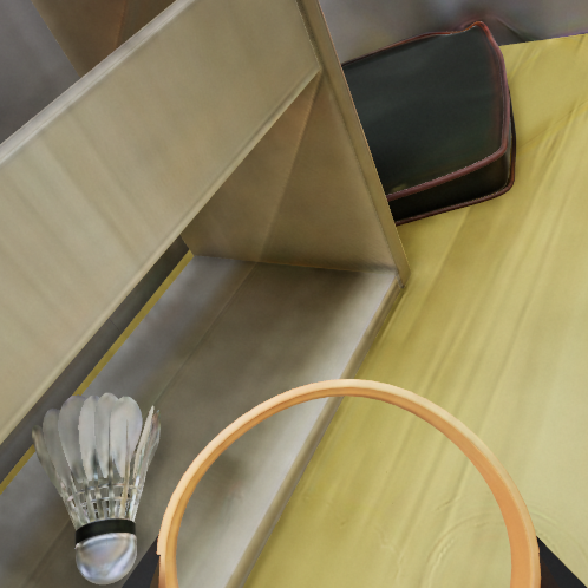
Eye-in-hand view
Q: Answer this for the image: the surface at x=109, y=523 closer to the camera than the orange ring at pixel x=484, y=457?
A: no
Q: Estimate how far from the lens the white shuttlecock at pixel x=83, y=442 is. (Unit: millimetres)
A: 286 mm
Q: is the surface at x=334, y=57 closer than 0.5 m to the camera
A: yes
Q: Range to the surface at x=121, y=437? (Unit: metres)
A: 0.296 m
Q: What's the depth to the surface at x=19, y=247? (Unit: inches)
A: 6.9 in
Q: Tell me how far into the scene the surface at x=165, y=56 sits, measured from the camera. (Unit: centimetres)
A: 21.0 cm
